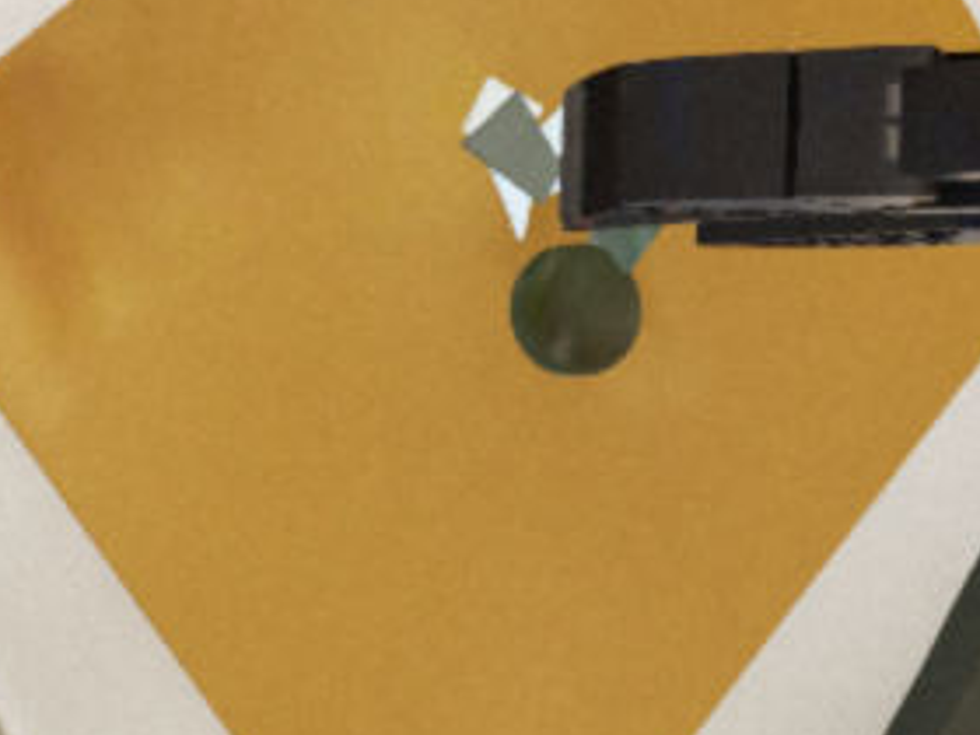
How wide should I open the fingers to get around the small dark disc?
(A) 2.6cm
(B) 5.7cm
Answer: A
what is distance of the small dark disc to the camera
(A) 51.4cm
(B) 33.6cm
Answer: A
